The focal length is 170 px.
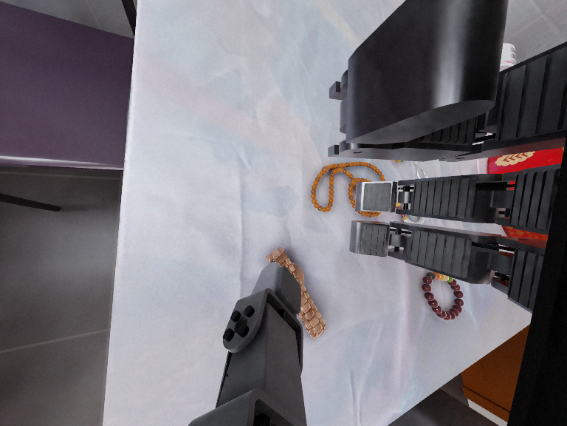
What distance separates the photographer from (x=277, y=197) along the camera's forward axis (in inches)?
6.69

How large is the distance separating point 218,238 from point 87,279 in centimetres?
88.7

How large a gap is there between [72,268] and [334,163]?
39.11 inches

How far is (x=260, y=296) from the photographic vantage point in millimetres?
72

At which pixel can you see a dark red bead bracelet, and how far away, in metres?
[455,307], 0.239 metres

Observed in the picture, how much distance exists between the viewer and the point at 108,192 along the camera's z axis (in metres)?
0.72

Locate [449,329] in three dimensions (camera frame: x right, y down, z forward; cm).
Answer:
(22.8, 16.0, 23.3)

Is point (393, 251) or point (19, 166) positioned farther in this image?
point (19, 166)

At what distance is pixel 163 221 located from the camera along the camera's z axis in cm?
13.0

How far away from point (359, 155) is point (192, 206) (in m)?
0.13

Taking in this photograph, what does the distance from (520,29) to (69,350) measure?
6.683 ft

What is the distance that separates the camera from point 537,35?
66.9 centimetres

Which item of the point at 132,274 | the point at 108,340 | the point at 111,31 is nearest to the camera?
the point at 132,274

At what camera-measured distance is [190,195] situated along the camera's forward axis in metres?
0.14

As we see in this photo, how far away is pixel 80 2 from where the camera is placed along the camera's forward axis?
49.3 cm

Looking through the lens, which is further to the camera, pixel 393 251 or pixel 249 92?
pixel 249 92

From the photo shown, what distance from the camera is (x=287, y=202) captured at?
0.17 meters

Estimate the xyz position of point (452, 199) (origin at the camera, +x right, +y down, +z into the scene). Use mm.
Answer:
(92, -7, 92)
